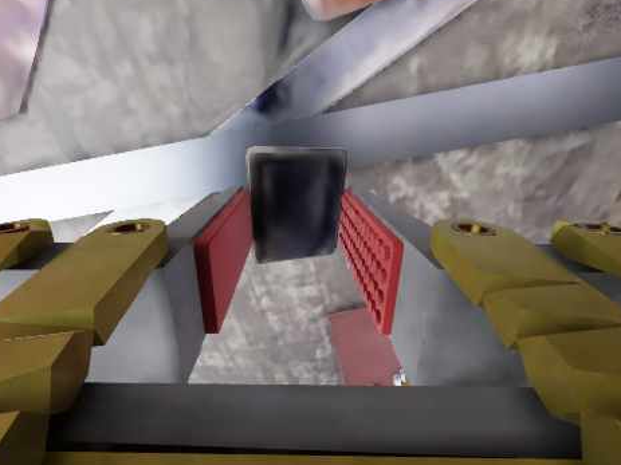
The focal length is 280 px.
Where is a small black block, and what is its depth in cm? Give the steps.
Position in the image: (311, 205)
Opposite edges: (297, 147), (297, 258)
Apparent size = 258 - 147 = 111 px
True size ≈ 4.3 cm
Distance = focal length × true size / apparent size = 280 × 4.3 / 111 = 10.8 cm
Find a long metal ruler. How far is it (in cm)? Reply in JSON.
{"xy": [574, 95], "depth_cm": 13.5}
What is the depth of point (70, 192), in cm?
15.8
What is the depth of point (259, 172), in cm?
9.8
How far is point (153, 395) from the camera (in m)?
0.021
